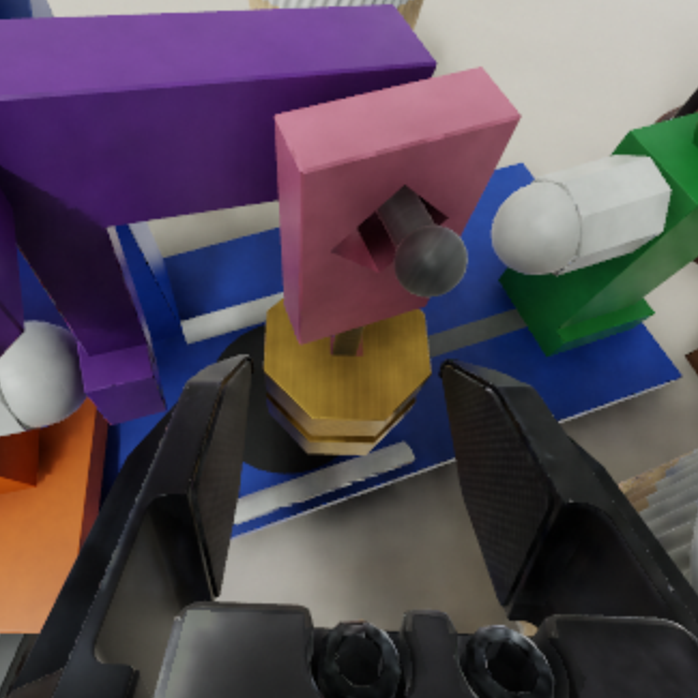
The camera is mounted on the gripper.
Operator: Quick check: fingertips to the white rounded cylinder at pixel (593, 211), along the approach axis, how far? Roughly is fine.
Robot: 1 centimetre.
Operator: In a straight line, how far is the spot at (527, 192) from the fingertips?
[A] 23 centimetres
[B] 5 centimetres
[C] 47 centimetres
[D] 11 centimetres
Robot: [B]
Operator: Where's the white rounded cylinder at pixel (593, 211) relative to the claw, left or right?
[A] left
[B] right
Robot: [B]
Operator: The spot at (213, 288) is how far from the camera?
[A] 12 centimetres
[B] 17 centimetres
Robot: [B]
